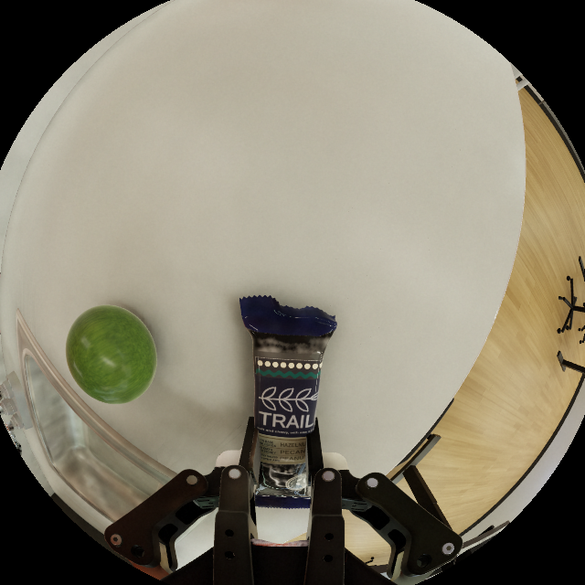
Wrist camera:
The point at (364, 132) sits 4.4 in from the camera.
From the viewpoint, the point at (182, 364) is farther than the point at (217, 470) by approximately 2.0 in.
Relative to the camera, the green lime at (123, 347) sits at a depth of 3.2 in.
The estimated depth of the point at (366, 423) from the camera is 5.1 in.
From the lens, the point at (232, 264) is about 4.7 in away.
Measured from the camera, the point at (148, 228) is 4.6 in away.
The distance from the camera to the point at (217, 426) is 5.1 in.
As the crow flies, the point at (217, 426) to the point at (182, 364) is 2.0 in.
